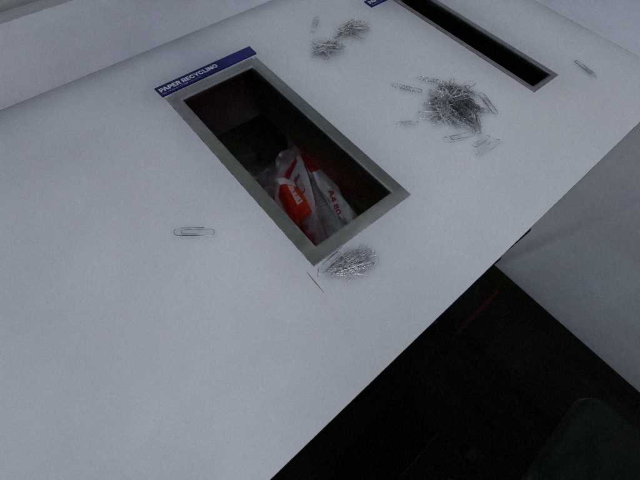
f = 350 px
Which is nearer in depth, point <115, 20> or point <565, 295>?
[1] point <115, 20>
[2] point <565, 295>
[1] point <115, 20>
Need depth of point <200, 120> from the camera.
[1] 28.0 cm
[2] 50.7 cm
[2] 50.7 cm
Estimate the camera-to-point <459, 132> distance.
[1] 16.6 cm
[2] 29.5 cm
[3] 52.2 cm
[3] 52.2 cm
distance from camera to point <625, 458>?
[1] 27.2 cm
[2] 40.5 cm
[2] 40.5 cm
